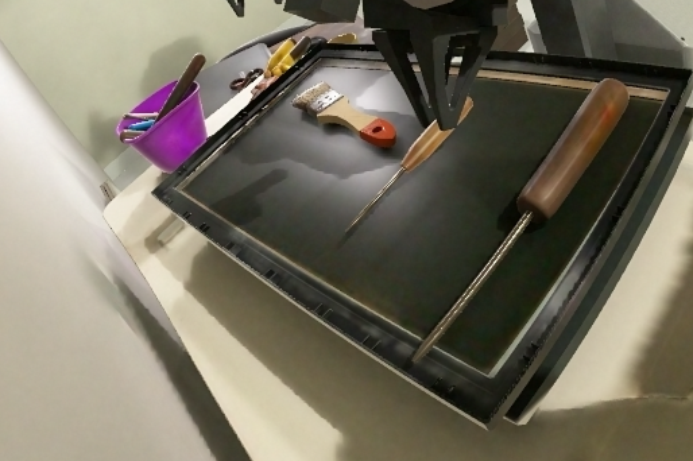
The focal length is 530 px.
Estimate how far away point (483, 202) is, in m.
0.329
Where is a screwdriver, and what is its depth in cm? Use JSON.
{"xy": [572, 152], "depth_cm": 29.6}
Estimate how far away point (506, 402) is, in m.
0.216
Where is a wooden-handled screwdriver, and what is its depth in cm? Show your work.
Location: (434, 140)
Edge pixels: (345, 232), (439, 130)
Span in the image = √((439 - 345)² + (232 - 130)²) = 139 px
Real span ≈ 9.9 cm
Depth = focal length · real span / span in the image = 530 · 9.9 / 139 = 37.7 cm
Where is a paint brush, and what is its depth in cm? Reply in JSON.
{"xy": [372, 132], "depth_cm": 43.1}
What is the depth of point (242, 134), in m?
0.580
